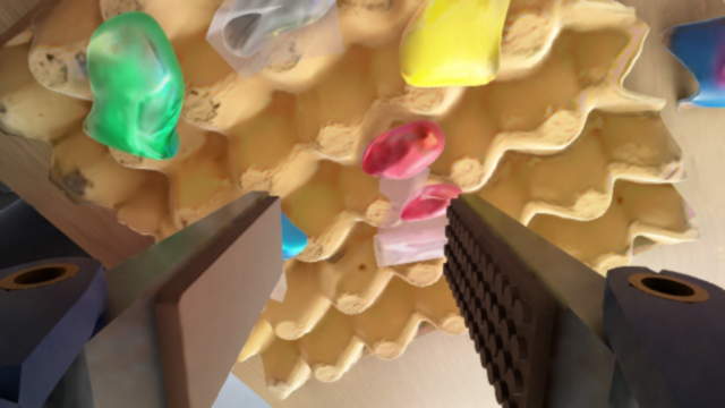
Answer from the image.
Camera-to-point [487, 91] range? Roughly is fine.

around 23 cm

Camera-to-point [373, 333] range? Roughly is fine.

around 28 cm

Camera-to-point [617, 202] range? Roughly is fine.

around 25 cm

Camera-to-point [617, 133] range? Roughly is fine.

around 23 cm

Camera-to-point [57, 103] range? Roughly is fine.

around 22 cm

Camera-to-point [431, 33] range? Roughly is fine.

around 16 cm

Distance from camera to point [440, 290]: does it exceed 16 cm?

yes

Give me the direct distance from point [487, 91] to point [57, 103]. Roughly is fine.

around 24 cm

